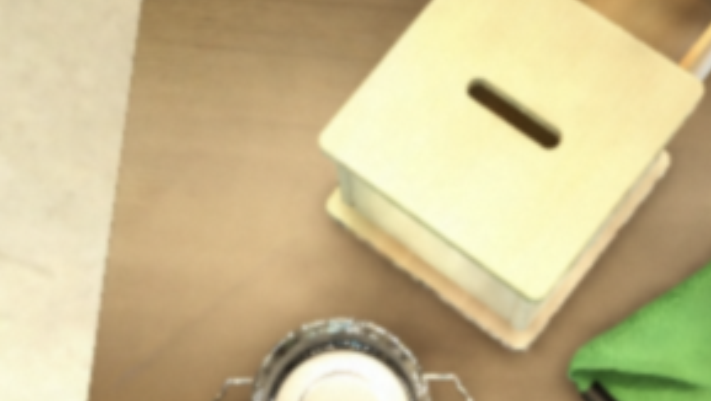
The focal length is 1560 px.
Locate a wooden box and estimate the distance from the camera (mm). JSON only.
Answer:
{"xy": [498, 232], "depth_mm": 815}

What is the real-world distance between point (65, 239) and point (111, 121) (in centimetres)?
14.6

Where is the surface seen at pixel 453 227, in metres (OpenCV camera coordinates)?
(0.051, 0.014, 0.817)

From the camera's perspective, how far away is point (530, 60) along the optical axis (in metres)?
0.85

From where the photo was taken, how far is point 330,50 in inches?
38.39

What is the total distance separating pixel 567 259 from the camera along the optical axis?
0.81m

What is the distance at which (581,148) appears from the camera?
2.720 ft

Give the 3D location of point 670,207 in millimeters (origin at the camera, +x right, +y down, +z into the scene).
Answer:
(185, 5, 933)

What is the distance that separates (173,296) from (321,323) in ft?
0.32

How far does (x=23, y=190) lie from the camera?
1718 mm

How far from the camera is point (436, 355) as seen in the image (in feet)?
2.98

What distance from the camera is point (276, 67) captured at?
97.3 cm

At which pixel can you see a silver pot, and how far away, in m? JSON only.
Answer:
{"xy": [318, 377], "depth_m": 0.907}

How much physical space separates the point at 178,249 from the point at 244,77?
0.387 feet

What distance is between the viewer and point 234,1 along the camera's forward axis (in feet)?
3.25
